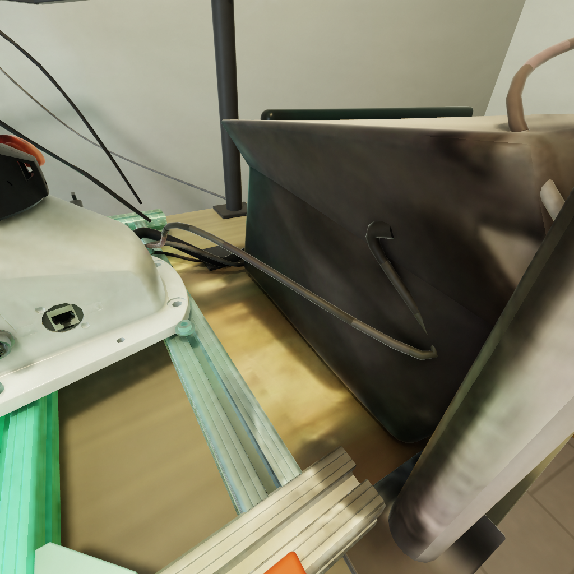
Prompt: what depth is pixel (216, 515) at
(in millimeters) Tell me briefly.
Response: 186mm, roughly.

Prompt: what depth is pixel (137, 490) at
(in millimeters) Tell me briefly.
Response: 196mm, roughly.

Prompt: what depth is pixel (273, 63) at
(in millimeters) Tell me briefly.
Response: 1040mm, roughly.

Prompt: what depth is pixel (544, 211) at
(in millimeters) Tell me briefly.
Response: 94mm, roughly.

